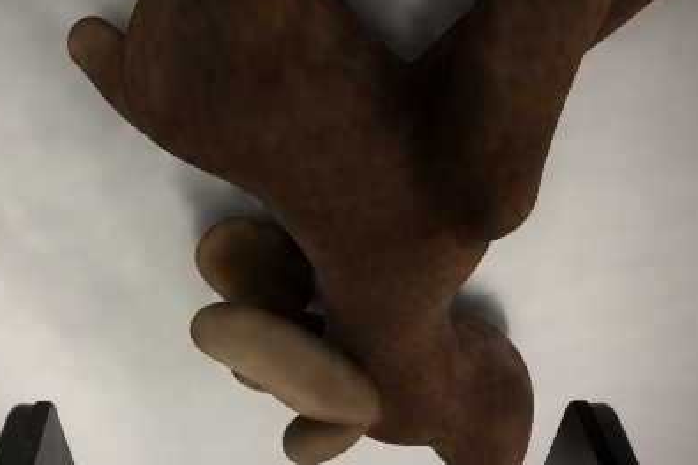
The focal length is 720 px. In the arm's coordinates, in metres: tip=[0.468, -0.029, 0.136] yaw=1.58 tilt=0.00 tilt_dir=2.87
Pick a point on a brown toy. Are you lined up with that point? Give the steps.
Brown toy: pixel (442, 126)
Going straight down, the gripper lands at: (306, 233)
Offset right in the picture: about 0.029 m
Offset up in the picture: about 0.026 m
Picture right, in the arm's axes = (cos(yaw), sin(yaw)) = (cos(1.58), sin(1.58)) = (-0.009, 1.000)
Picture up, in the arm's axes = (-sin(yaw), cos(yaw)) = (-1.000, -0.009)
Move = offset right * picture right + offset up * picture up = 0.029 * (-0.009, 1.000) + 0.026 * (-1.000, -0.009) = (-0.026, 0.029) m
Target = tip + move = (0.468, -0.029) + (-0.026, 0.029) = (0.442, 0.000) m
Length of the move = sqrt((-0.026)^2 + 0.029^2) = 0.039 m
Lined up (within 0.02 m)? 0.039 >= 0.02, so no
